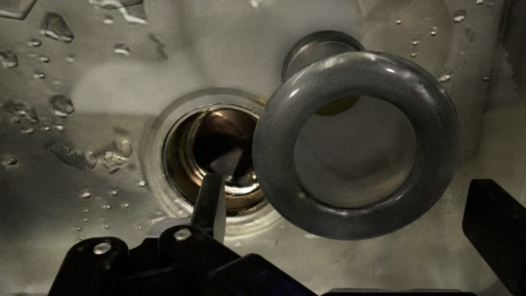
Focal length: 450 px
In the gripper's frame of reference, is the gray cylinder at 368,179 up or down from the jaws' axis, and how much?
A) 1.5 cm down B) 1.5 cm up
A) 1.5 cm down
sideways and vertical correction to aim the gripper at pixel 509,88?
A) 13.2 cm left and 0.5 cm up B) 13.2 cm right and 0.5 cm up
B) 13.2 cm right and 0.5 cm up
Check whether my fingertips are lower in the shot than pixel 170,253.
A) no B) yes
A) no
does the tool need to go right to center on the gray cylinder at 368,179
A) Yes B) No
A) Yes
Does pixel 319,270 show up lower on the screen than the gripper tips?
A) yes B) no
A) yes
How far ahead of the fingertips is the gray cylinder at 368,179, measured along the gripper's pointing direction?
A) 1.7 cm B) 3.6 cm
B) 3.6 cm
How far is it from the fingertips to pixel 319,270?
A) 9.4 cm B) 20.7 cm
B) 20.7 cm
